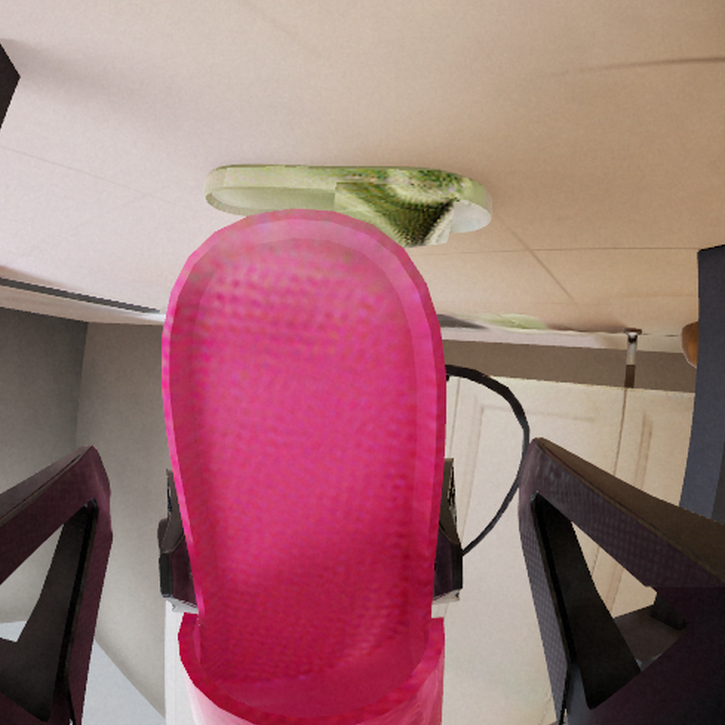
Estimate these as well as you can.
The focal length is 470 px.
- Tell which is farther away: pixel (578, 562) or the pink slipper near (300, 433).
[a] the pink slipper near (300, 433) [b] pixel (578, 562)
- [a] the pink slipper near (300, 433)
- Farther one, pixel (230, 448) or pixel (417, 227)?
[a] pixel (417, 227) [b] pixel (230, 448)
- [a] pixel (417, 227)
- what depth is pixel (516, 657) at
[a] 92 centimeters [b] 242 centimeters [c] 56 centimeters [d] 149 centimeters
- [a] 92 centimeters
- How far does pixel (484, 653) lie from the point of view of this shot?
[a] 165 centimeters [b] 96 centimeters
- [b] 96 centimeters
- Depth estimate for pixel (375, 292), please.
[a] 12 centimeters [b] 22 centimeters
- [a] 12 centimeters
